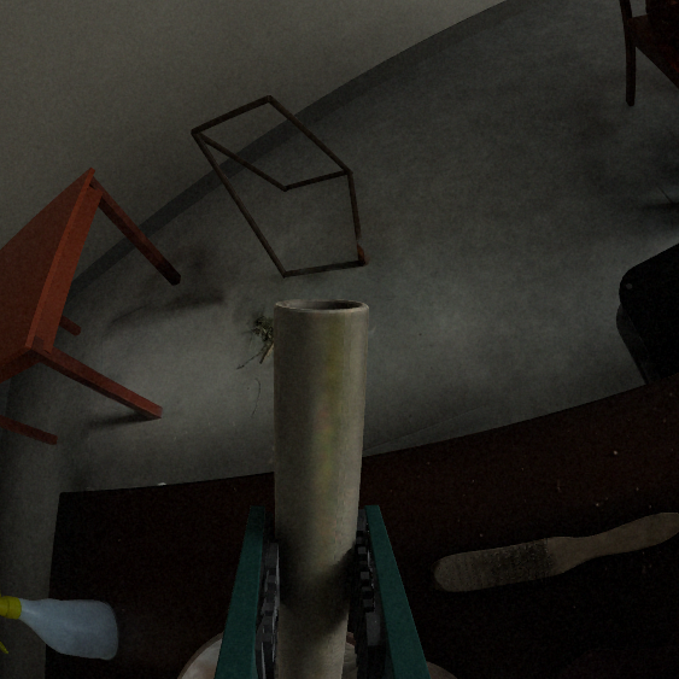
> Tell me the distance from the camera to the wooden wire brush at x=522, y=561. Tell me briefly.
Depth: 329 mm.
> What's the camera-distance offset of the white spray bottle at x=83, y=636 beyond pixel x=325, y=565? Answer in a sentence.
The white spray bottle at x=83, y=636 is 331 mm farther back.
> From the camera's point of view, which is nearer: pixel x=608, y=659 or pixel x=343, y=469? Answer in a sentence.
It looks like pixel x=343, y=469 is nearer.
> Who's farther from the camera here, the off-white pipe at x=306, y=415 or pixel x=590, y=516? Answer in a sentence.
That would be pixel x=590, y=516.
> How far is pixel x=346, y=466 from where the picture was taken? Answer in a sentence.
It's roughly 102 mm from the lens.
> So how far away from us is pixel x=578, y=516 in this picture? Answer in a sentence.
It's roughly 334 mm from the lens.
> camera to pixel x=18, y=275 distance pls
Tell me briefly.
1317 mm from the camera.
